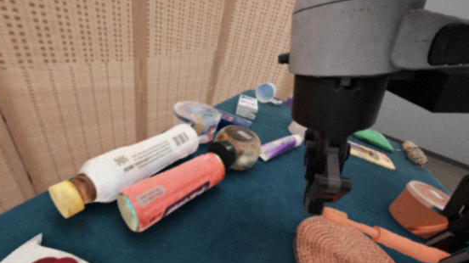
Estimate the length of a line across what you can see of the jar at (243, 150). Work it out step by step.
Actual size ~ 9.2 cm
Edge pixels: (227, 126), (253, 165)
Size in the image = sqrt((253 - 227)**2 + (165 - 126)**2) = 47 px
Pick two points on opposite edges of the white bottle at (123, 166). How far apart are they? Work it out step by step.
Actual size ~ 18.9 cm
Edge pixels: (79, 193), (190, 126)
Size in the image = sqrt((190 - 79)**2 + (193 - 126)**2) = 130 px
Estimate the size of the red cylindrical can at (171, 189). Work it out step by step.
Actual size ~ 15.3 cm
Edge pixels: (121, 215), (223, 164)
Size in the image = sqrt((223 - 121)**2 + (215 - 164)**2) = 114 px
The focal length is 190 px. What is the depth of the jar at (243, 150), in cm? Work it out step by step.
Distance = focal length * actual size / size in the image = 190 * 9.2 / 47 = 37.2 cm
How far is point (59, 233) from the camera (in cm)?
20.7
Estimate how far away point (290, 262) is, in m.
0.243
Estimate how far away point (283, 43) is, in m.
1.114
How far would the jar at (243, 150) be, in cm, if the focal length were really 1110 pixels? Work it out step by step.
Distance = focal length * actual size / size in the image = 1110 * 9.2 / 47 = 217.3 cm
